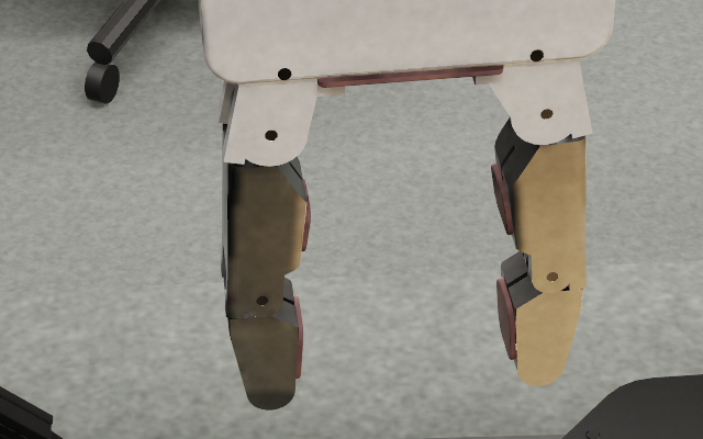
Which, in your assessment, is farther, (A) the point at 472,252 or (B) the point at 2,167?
(B) the point at 2,167

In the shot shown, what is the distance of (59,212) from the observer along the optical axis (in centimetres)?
229.1

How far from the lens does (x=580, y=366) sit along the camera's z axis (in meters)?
2.053

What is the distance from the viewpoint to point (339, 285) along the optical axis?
217.1 cm

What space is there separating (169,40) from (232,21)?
200.5 centimetres

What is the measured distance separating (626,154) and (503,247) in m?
0.273

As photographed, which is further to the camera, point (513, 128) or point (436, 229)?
point (436, 229)

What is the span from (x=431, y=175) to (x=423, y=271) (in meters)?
0.206

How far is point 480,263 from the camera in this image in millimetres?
2206

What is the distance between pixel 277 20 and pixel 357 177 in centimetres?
170.0

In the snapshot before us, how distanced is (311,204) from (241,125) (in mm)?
1624

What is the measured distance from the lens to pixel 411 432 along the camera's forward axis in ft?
6.442

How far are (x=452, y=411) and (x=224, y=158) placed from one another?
1.334 meters

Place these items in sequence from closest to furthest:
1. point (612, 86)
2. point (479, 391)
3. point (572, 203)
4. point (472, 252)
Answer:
point (572, 203) → point (479, 391) → point (472, 252) → point (612, 86)

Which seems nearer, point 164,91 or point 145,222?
point 145,222

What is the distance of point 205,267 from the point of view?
7.217ft

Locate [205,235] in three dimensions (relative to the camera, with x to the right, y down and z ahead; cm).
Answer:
(-18.3, 2.0, 225.2)

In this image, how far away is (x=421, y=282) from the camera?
2.176m

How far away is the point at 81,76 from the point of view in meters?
2.555

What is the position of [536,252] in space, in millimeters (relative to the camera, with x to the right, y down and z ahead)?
(76, 14, 735)

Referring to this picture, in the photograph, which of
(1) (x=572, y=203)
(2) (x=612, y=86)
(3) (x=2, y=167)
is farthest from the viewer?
(2) (x=612, y=86)

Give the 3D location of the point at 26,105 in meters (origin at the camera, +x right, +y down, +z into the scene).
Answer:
(-0.452, -0.158, 2.492)

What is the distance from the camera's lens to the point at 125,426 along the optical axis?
1.971m
